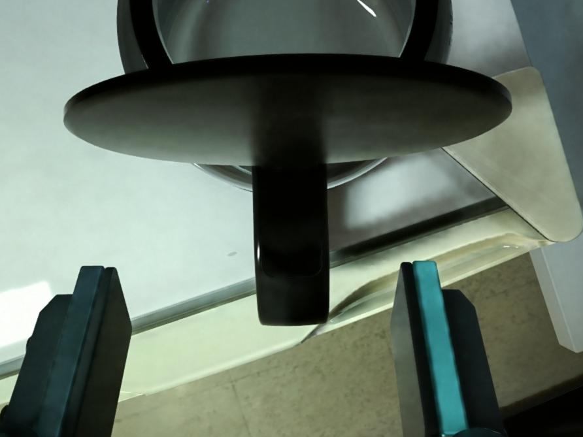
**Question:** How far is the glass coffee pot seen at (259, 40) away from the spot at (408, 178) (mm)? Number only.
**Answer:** 125

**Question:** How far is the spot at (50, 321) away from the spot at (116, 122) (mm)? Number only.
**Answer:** 55

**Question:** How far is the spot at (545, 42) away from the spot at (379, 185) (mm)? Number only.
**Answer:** 236

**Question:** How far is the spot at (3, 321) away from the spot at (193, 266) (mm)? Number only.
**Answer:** 122

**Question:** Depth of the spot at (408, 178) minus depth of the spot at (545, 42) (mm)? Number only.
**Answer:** -129

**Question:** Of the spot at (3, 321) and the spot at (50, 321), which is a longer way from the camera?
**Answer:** spot at (3, 321)

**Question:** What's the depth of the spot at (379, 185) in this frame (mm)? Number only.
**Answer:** 403

